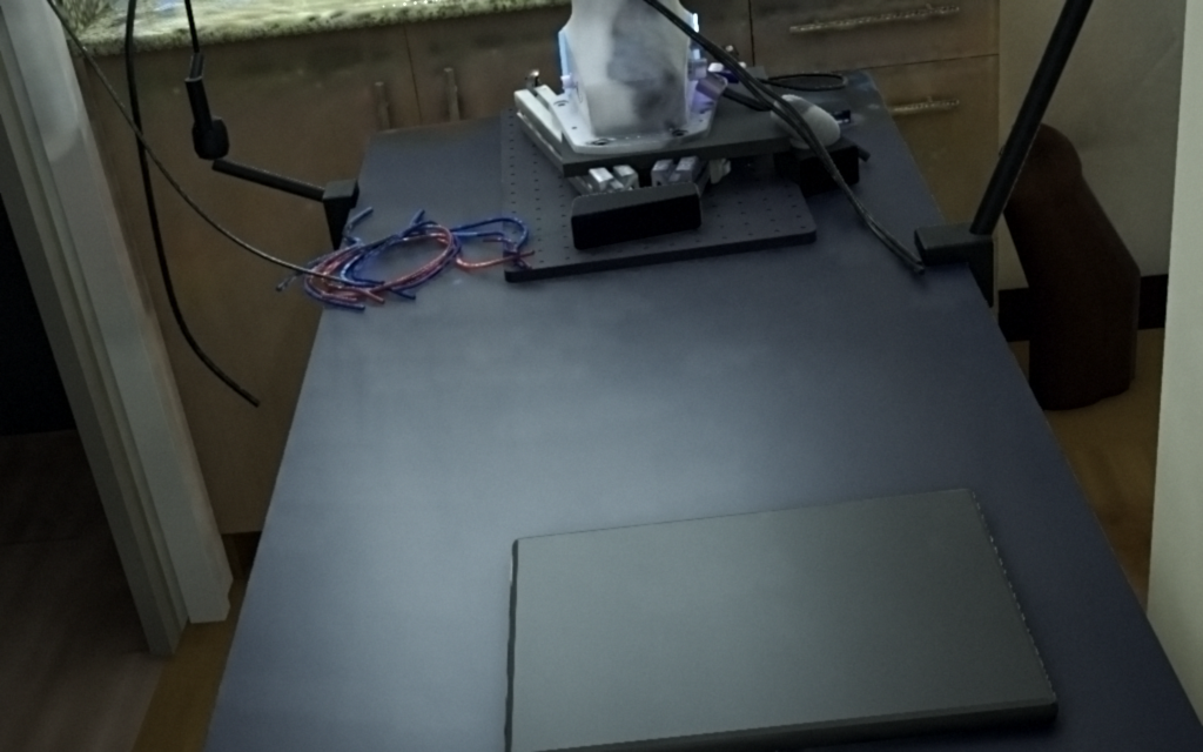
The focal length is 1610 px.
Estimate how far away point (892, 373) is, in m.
1.322
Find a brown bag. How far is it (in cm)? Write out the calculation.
Position in the image: (1083, 337)
Edges: (1053, 127), (1096, 402)
Apparent size = √((1096 - 1053)² + (402 - 127)²) = 278 px
Real size ≈ 46.7 cm
Distance = focal length · real size / apparent size = 1610 · 46.7 / 278 = 270.5 cm
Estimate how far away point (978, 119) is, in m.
2.107
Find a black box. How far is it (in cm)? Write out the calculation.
Position in the image: (663, 215)
Edges: (571, 224), (701, 203)
Apparent size = √((701 - 571)² + (224 - 203)²) = 132 px
Real size ≈ 12.8 cm
Distance = focal length · real size / apparent size = 1610 · 12.8 / 132 = 156.1 cm
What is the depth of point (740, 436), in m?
1.265
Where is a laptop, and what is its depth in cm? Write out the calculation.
Position in the image: (832, 582)
Edges: (507, 658), (1018, 604)
Apparent size = √((1018 - 507)² + (658 - 604)²) = 514 px
Real size ≈ 32.7 cm
Distance = focal length · real size / apparent size = 1610 · 32.7 / 514 = 102.4 cm
